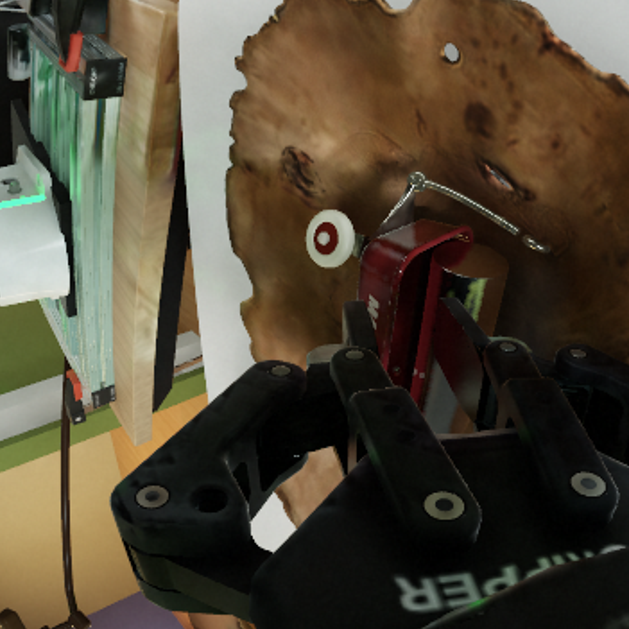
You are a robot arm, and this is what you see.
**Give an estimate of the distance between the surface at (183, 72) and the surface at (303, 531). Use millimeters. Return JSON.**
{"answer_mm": 361}

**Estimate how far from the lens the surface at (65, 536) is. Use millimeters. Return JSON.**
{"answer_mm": 758}

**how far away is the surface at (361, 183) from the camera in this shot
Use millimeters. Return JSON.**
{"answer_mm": 217}

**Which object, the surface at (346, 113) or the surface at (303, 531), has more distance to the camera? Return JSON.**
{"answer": "surface at (346, 113)"}

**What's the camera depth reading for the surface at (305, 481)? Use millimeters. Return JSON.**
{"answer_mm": 299}

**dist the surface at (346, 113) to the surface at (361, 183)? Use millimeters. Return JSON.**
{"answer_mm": 32}

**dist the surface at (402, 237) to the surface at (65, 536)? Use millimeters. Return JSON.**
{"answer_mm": 847}

